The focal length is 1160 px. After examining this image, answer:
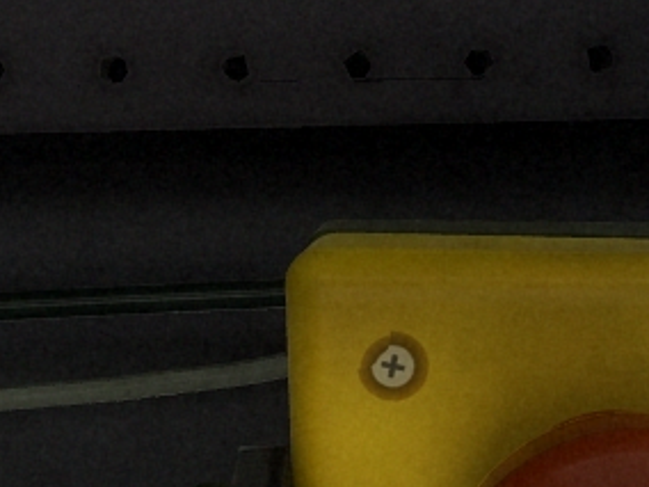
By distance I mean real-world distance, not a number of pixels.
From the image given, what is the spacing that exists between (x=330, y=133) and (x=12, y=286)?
78 mm

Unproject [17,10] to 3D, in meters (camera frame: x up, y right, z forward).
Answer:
(0.048, -0.063, 0.243)

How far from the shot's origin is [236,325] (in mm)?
260

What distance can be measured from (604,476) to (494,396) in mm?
36

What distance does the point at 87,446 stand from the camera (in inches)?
10.35

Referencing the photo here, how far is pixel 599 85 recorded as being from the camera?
0.805 feet

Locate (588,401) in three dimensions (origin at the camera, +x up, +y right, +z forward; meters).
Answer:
(-0.019, 0.031, 0.137)

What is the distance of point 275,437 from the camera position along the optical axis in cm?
26.3

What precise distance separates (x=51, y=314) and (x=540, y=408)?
0.423 ft

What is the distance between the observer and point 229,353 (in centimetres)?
26.1

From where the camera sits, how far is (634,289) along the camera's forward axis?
0.135 metres

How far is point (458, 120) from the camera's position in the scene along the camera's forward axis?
246mm

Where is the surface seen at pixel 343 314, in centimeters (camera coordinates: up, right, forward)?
(-0.8, 0.2, 13.6)

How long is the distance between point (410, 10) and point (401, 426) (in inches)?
5.02

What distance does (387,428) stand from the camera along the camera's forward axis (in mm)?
138

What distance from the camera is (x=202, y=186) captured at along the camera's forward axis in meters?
0.257
